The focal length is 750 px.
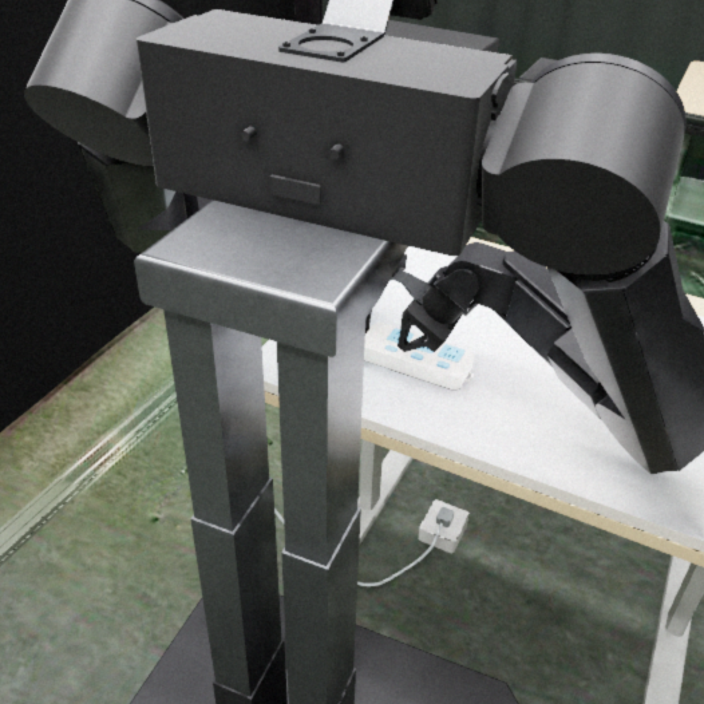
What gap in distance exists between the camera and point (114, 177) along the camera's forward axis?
0.748 meters

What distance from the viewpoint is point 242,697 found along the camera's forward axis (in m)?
0.870

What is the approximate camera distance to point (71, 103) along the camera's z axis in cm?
60.4

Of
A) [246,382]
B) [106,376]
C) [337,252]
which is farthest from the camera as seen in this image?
[106,376]

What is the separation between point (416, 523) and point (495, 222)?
4.475ft

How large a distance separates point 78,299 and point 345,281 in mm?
1439

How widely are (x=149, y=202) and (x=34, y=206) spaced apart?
0.882 metres

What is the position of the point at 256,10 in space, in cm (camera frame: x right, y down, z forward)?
(-26.4, -94.5, 206.3)

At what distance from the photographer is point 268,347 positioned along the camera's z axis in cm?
116.4

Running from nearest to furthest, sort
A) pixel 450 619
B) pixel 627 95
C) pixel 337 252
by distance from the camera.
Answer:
pixel 627 95 → pixel 337 252 → pixel 450 619

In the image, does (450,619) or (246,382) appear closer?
(246,382)

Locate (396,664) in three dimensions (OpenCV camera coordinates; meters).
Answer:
(0.075, 0.521, 1.274)

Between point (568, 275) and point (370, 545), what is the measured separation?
50.58 inches

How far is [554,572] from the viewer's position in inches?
67.21

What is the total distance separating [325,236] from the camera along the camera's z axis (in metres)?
0.559

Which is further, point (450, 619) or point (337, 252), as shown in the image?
point (450, 619)

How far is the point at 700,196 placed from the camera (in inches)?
95.64

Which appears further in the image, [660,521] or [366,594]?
[366,594]

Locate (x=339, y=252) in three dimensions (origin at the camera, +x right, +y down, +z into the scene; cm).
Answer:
(-0.9, -7.2, 54.1)

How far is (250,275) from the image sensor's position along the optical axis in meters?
0.514

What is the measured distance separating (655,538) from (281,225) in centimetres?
63.9

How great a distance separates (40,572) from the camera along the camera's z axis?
1.687 meters

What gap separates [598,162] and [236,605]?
55.0 centimetres
